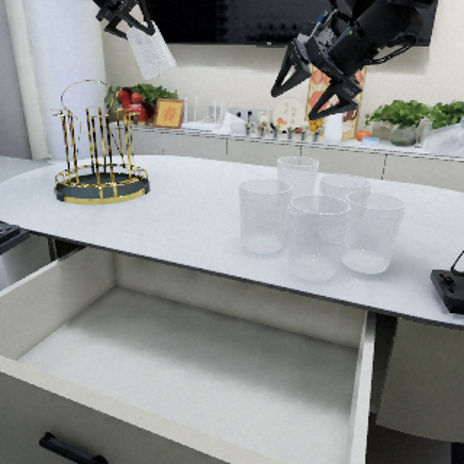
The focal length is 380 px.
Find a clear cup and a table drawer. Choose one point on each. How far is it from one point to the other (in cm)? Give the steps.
Clear cup: at (376, 238), depth ≈ 50.2 cm
Table drawer: at (229, 412), depth ≈ 50.3 cm
Offset in the image plane ≈ 30.1 cm
Depth offset = 50.3 - 50.2 = 0.1 cm
Distance = √(offset in the image plane² + depth offset²) = √(30.1² + 0.1²) = 30.1 cm
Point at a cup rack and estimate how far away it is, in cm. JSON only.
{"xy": [87, 192], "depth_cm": 82.1}
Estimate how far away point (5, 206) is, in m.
0.734
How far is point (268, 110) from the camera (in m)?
2.406
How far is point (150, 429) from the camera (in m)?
0.317
